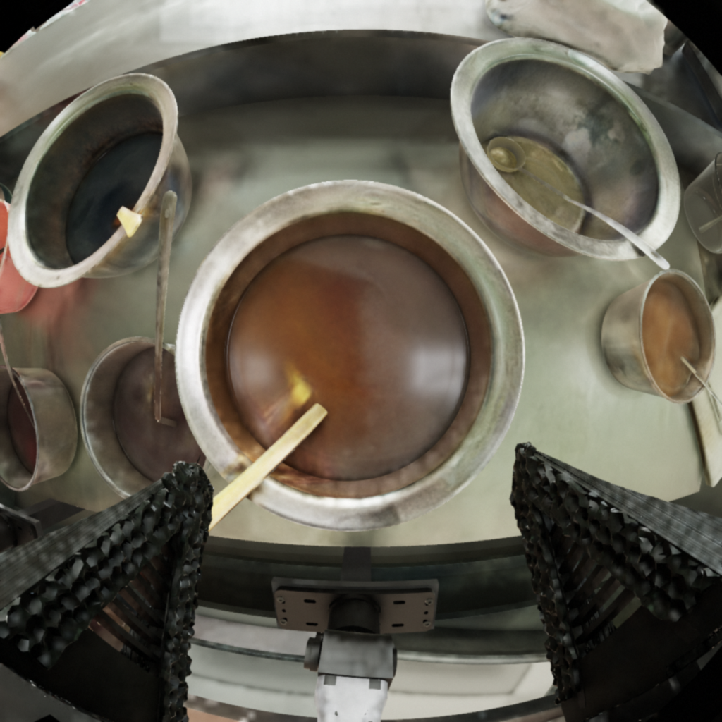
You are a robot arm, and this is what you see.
- distance from fingertips to the ladle located at (163,261): 28.4 centimetres
- the spot at (423,596) distance along gripper axis: 13.1 centimetres
- side shift to align with the spot at (367,253): 1.4 centimetres right
- fingertips to the spot at (221,319): 23.5 centimetres
